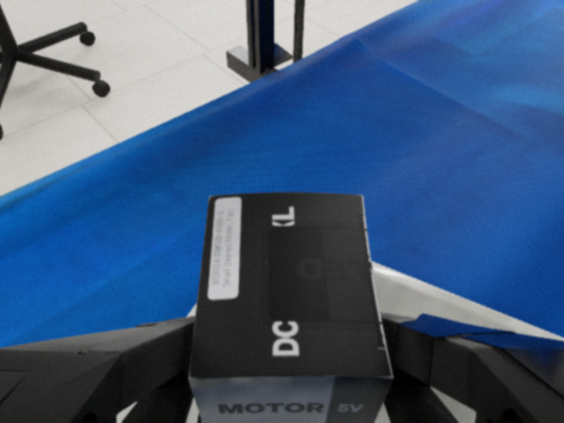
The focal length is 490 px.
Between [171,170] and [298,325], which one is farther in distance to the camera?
[171,170]

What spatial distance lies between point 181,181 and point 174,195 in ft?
0.053

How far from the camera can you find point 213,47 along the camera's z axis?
1.943m

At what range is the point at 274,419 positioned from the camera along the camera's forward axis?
0.133m

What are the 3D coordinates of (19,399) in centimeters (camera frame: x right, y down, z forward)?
(-3.8, 2.7, 7.0)

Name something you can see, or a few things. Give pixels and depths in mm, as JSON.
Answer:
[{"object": "black box", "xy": [298, 349], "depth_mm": 116}]

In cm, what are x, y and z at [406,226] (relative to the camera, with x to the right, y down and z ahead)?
(9.4, 1.2, 37.6)

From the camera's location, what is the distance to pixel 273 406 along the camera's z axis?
0.126 meters

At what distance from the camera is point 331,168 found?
0.418 m

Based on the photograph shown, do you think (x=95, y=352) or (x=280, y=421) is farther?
(x=280, y=421)

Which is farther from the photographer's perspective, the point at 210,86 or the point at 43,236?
the point at 210,86

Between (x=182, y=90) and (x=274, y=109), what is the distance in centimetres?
136.3

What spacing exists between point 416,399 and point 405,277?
0.173 meters

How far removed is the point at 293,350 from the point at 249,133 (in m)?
0.348

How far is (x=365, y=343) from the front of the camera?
119mm

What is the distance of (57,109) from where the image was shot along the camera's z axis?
1.669 m

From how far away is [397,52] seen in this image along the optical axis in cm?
54.1

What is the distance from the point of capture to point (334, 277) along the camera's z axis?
0.428 feet
